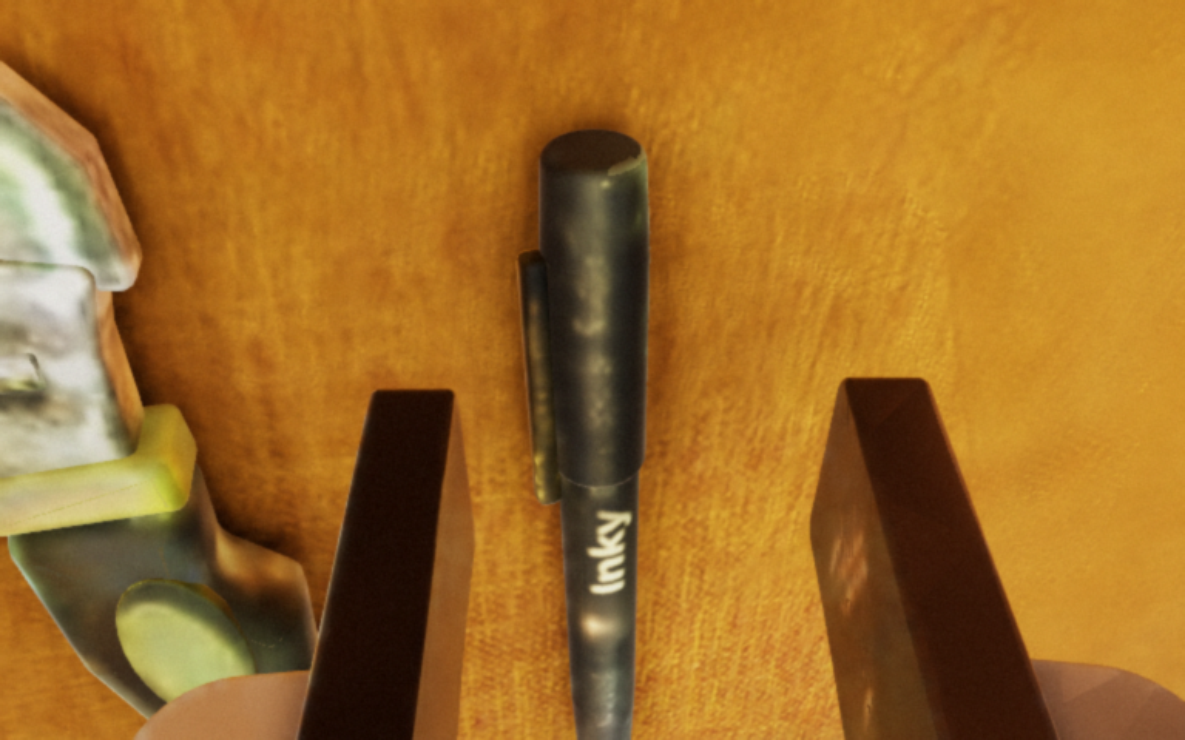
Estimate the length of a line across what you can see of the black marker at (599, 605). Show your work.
Real size ≈ 1.2 cm
Edge pixels: (566, 605), (636, 605)
Size in pixels = 636 - 566 = 70 px
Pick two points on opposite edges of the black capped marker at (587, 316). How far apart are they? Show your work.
Real size ≈ 1.7 cm
Edge pixels: (520, 316), (647, 316)
Size in pixels = 647 - 520 = 127 px
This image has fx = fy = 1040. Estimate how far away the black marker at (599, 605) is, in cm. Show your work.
Distance from the camera = focal length × real size / size in pixels = 1040 × 1.2 / 70 = 17.8 cm
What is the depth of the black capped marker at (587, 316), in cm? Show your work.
Distance from the camera = focal length × real size / size in pixels = 1040 × 1.7 / 127 = 13.9 cm
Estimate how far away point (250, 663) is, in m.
0.15
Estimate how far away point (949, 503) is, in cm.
7.6
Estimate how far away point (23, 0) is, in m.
0.11
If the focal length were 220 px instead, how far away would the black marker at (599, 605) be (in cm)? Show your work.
Distance from the camera = focal length × real size / size in pixels = 220 × 1.2 / 70 = 3.8 cm
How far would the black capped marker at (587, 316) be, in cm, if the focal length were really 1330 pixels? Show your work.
Distance from the camera = focal length × real size / size in pixels = 1330 × 1.7 / 127 = 17.8 cm
